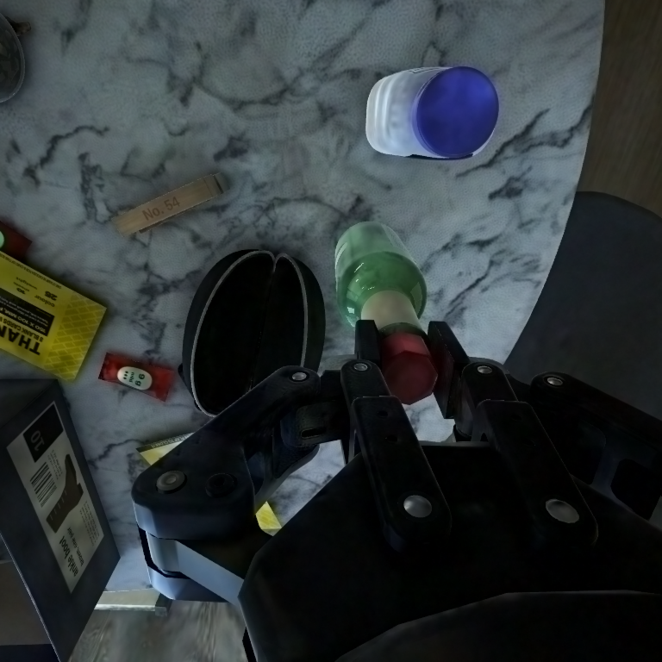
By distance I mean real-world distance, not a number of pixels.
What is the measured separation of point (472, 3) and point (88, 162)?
0.306 meters

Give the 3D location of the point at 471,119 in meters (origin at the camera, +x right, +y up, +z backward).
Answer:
(0.067, 0.100, -0.202)

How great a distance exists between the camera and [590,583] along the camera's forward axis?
0.224ft

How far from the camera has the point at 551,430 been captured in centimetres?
12.1

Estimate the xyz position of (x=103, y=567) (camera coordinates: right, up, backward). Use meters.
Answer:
(-0.263, -0.274, -0.494)

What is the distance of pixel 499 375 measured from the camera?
12.4cm

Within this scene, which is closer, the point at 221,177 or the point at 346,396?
the point at 346,396

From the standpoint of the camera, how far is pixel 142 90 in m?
0.316

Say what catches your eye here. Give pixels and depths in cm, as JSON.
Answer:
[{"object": "yellow packet", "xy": [48, 327], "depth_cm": 39.1}, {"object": "light tan block", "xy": [146, 216], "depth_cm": 30.6}, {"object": "red sachet", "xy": [139, 374], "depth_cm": 41.1}, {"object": "green bottle", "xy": [389, 276], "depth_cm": 21.0}]

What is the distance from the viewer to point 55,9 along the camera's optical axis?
0.967ft

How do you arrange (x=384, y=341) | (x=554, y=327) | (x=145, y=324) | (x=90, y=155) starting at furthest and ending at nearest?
(x=554, y=327), (x=145, y=324), (x=90, y=155), (x=384, y=341)

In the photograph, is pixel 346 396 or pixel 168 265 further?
pixel 168 265

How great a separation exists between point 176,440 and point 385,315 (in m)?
0.337

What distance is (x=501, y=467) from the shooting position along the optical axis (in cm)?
8.9

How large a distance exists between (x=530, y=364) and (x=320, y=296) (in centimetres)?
56.5

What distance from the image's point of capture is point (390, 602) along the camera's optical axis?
0.213 feet

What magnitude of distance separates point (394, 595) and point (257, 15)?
1.156 ft

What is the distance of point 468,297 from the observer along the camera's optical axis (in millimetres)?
386
